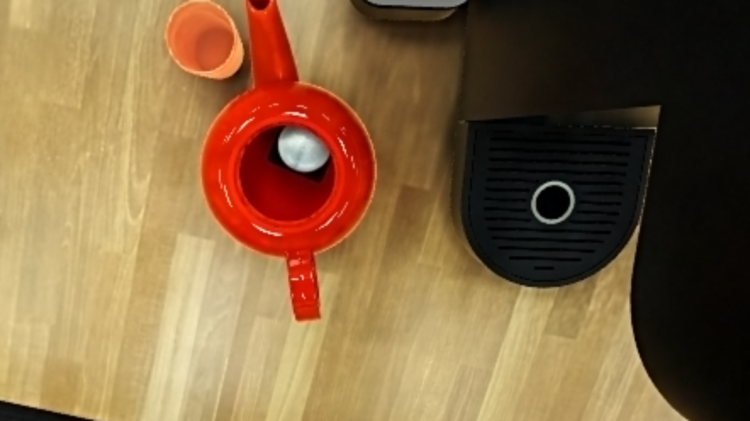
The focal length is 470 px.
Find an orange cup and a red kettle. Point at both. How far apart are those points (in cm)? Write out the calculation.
Orange cup: pixel (187, 31), depth ≈ 29.3 cm
Red kettle: pixel (262, 206), depth ≈ 33.4 cm
Offset across the image ≈ 11.4 cm
Depth offset = 33.4 − 29.3 = 4.1 cm
Distance = √(offset across the image² + depth offset²) = √(11.4² + 4.1²) = 12.1 cm
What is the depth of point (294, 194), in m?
0.333
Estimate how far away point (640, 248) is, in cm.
14.3
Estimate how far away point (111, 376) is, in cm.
36.4
